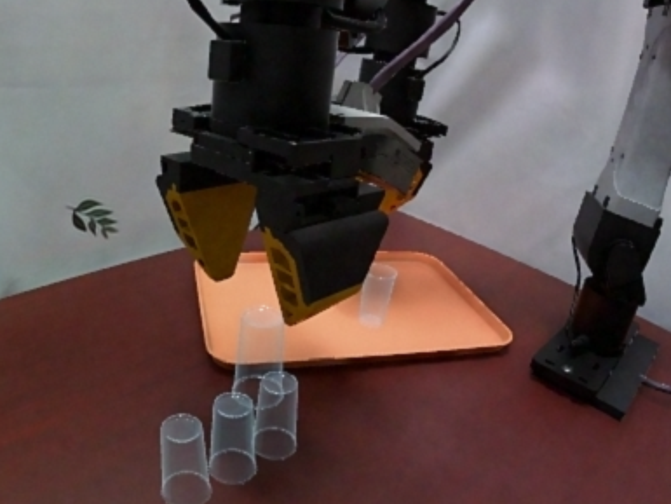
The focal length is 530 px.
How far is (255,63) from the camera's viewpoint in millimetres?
216

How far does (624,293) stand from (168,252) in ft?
1.63

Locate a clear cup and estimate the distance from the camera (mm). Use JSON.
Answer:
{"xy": [267, 374], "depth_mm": 294}

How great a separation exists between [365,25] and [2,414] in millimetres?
357

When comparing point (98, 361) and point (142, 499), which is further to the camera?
point (98, 361)

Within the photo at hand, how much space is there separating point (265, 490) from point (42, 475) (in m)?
0.15

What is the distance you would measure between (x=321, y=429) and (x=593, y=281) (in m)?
0.31

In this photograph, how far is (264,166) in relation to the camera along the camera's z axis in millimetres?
220

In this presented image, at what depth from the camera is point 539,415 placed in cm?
41.0

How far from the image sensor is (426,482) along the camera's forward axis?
0.33 meters

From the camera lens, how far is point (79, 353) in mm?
407

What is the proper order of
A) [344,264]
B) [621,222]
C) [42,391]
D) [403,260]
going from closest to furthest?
[344,264], [42,391], [621,222], [403,260]

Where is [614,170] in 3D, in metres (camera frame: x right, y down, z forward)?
(0.250, -0.078, 0.433)

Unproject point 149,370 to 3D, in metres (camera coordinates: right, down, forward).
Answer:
(-0.150, 0.093, 0.402)

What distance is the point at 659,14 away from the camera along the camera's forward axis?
0.38m

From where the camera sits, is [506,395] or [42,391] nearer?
[42,391]

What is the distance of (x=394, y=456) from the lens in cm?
35.1

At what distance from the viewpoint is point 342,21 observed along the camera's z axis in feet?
0.85
